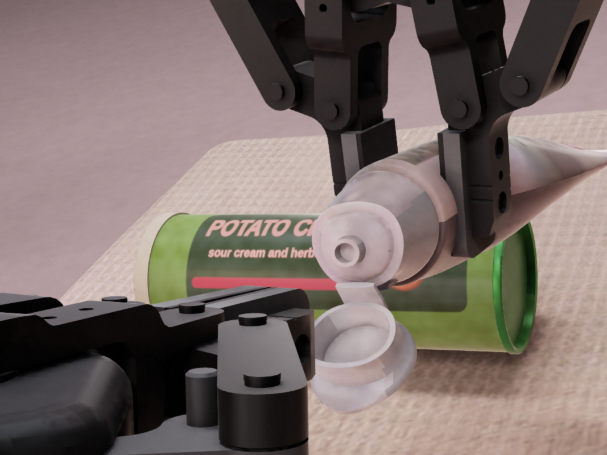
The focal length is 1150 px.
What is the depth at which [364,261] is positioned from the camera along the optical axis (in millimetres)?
302

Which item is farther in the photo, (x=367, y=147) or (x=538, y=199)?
(x=538, y=199)

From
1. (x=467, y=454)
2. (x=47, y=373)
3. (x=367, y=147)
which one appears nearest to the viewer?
(x=47, y=373)

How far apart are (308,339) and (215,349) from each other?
0.040 m

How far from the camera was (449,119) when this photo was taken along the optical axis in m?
0.315

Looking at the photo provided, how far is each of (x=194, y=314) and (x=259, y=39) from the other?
14.7 cm

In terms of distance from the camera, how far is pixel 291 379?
0.155 m

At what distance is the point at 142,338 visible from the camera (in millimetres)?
191

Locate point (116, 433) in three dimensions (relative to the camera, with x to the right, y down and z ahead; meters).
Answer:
(-0.025, 0.028, 0.156)

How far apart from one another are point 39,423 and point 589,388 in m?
0.383

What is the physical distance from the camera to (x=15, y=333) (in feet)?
0.541

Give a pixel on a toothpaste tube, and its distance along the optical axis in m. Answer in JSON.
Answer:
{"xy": [353, 240], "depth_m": 0.301}

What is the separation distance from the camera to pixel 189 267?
552 mm

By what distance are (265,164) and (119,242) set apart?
5.02 inches

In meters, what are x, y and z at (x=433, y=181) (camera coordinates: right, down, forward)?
(0.036, -0.013, 0.318)

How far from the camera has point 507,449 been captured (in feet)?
1.524

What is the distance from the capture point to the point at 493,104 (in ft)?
1.026

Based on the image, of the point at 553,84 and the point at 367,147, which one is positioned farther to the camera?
the point at 367,147
